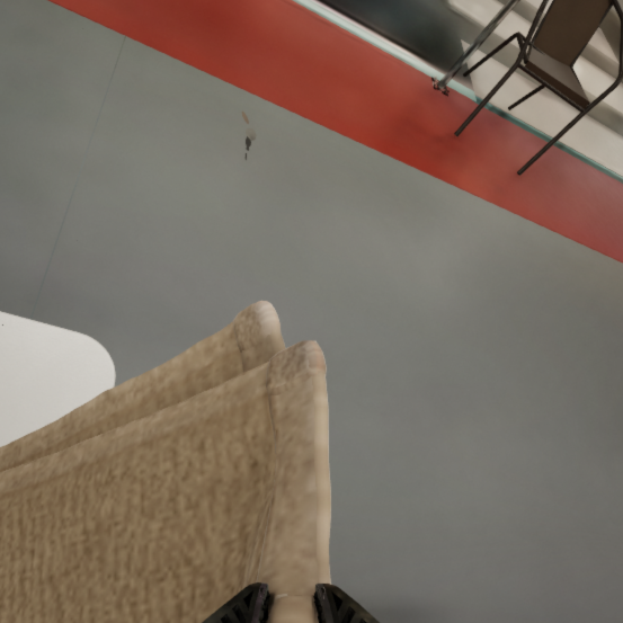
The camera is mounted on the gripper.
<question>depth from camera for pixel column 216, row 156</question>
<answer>179 cm</answer>
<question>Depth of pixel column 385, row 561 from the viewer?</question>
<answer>137 cm</answer>
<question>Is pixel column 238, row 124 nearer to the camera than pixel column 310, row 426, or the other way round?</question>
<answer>Pixel column 310, row 426</answer>
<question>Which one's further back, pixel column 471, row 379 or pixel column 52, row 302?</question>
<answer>Pixel column 471, row 379</answer>
